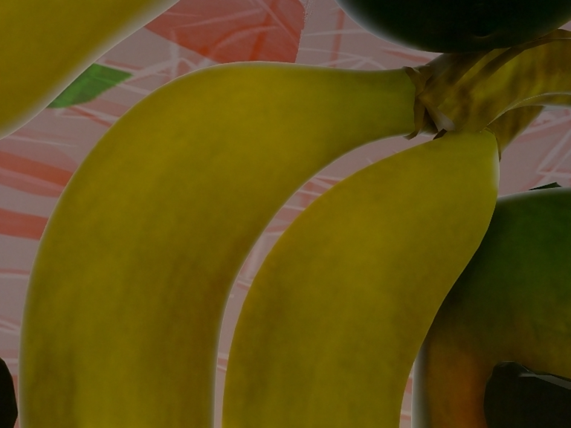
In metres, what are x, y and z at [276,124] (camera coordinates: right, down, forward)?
(-0.002, -0.017, 0.109)

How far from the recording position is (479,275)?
11.2cm

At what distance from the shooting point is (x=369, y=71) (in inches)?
5.02

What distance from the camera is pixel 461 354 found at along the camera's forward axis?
0.367 feet

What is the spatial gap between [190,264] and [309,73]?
48 mm

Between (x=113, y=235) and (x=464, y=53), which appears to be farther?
(x=464, y=53)

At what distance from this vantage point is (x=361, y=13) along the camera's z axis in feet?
0.381

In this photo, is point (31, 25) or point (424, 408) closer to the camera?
point (31, 25)

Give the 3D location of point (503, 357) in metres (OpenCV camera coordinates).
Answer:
(0.041, 0.027, 0.106)

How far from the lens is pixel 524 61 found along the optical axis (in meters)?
0.118

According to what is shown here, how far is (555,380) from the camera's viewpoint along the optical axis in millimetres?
76

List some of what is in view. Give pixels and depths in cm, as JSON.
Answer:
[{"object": "bananas", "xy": [376, 294], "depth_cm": 8.9}]

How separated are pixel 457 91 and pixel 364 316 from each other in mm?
56

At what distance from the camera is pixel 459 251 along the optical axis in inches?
3.77

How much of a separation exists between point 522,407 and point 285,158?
2.35 inches

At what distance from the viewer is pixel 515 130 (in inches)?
5.09

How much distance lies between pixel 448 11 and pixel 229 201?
0.054m
